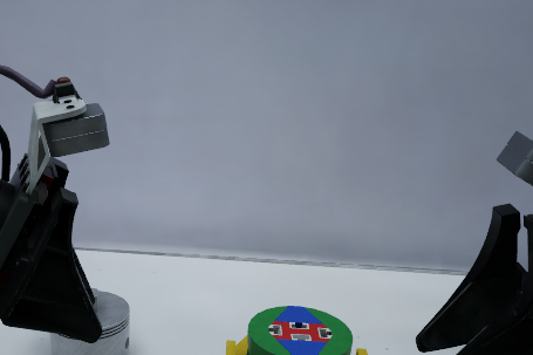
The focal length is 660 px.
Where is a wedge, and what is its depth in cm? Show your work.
Pixel: (292, 334)
Endpoints: (269, 329), (331, 333)
Apparent span = √((331 − 269)² + (333 − 329)²) = 62 px
Real span ≈ 4.5 cm
Depth = focal length × real span / apparent span = 660 × 4.5 / 62 = 47.9 cm
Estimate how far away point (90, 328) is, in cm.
50.6
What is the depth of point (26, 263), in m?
0.450
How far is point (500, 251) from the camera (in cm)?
48.3
